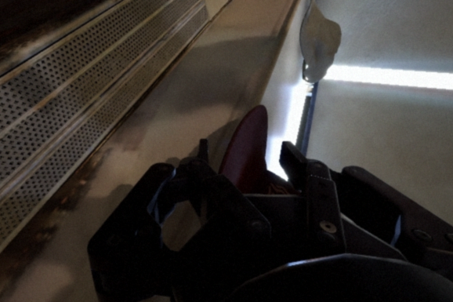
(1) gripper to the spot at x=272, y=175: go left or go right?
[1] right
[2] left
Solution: 1
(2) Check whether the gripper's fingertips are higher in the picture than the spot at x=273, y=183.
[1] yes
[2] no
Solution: 1
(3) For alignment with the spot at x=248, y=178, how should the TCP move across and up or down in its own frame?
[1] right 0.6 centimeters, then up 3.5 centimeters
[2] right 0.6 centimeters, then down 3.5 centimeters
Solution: 2
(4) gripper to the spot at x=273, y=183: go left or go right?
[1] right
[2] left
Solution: 1
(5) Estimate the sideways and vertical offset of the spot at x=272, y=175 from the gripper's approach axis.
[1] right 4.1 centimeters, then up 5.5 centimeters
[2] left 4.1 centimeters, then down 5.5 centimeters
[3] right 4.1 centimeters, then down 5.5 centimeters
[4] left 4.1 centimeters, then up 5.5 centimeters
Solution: 3
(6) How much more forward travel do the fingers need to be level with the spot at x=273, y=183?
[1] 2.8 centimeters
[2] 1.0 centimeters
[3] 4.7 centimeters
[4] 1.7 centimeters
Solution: 1
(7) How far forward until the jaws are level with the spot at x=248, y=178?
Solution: 0.6 centimeters
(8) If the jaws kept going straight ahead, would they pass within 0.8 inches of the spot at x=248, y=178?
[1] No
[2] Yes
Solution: 1
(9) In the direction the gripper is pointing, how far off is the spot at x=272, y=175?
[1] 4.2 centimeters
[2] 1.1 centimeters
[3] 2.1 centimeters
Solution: 1
